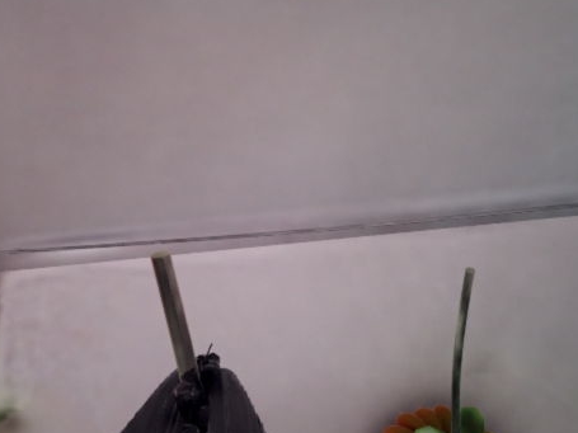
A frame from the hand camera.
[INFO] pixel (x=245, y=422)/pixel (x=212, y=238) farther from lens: Pixel (x=212, y=238)
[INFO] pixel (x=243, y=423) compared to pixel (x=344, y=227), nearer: Pixel (x=243, y=423)
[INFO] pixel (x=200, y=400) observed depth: 0.081m
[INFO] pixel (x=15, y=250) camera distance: 0.230m
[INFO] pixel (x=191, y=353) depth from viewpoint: 0.083m
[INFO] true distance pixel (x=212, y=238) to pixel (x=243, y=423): 0.164m
